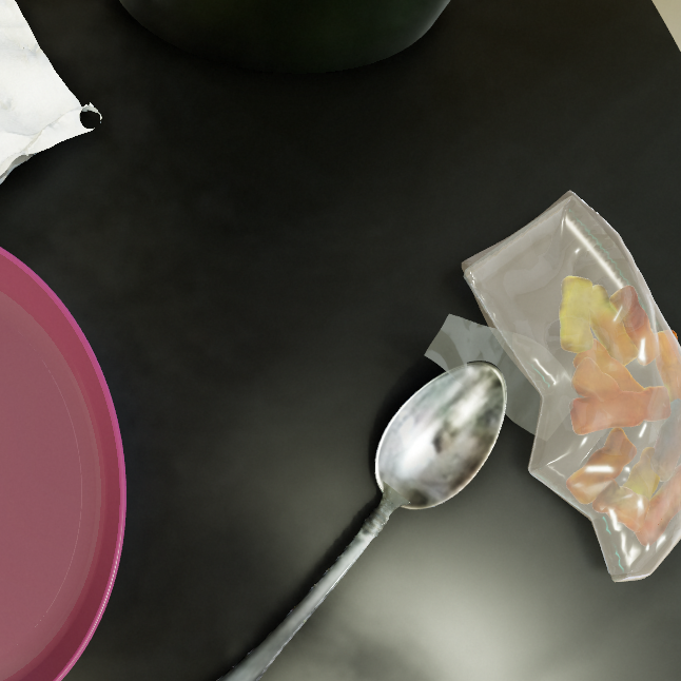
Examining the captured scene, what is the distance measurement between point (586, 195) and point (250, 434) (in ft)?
0.591

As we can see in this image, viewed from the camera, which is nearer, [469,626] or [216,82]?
[469,626]

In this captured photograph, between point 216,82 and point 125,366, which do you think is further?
point 216,82

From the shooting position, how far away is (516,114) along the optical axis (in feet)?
0.843

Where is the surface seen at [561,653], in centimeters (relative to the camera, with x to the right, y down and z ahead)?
(9.0, 12.0, 20.5)

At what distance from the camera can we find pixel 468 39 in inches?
10.38

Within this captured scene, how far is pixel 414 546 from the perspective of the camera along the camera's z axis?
0.667 feet

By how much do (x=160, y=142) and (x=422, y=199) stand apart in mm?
106

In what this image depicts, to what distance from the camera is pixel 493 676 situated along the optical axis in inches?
7.78

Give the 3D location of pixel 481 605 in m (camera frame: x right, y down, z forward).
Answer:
(0.054, 0.096, 0.203)

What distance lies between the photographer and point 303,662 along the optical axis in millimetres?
187

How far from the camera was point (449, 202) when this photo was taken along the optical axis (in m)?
0.238

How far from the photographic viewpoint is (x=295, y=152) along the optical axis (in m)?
0.230

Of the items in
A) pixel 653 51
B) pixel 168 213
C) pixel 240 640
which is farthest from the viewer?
pixel 653 51

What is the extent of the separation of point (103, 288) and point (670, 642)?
0.902 ft

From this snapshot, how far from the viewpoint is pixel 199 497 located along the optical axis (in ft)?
0.633

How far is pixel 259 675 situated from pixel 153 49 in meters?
0.250
